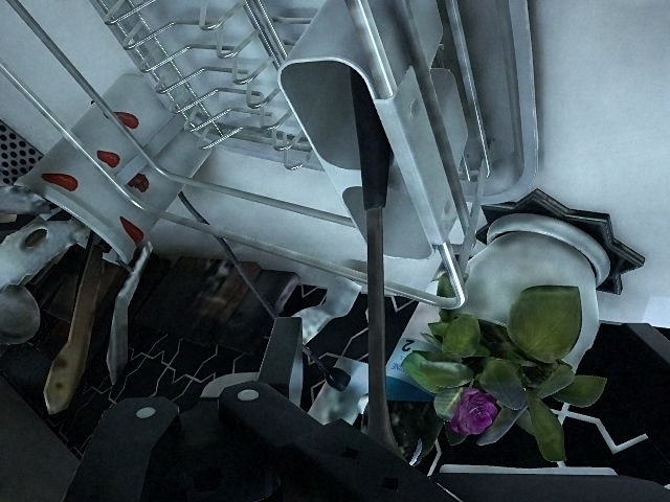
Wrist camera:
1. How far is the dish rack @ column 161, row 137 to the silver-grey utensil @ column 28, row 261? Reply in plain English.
Straight-line distance, the dish rack @ column 161, row 137 to the silver-grey utensil @ column 28, row 261: 0.176 m.
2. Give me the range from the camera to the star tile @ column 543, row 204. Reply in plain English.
Looking through the camera, the star tile @ column 543, row 204 is about 0.453 m away.
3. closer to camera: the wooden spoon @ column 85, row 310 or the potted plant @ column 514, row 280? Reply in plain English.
Of the potted plant @ column 514, row 280 and the wooden spoon @ column 85, row 310, the one nearer the lens is the potted plant.
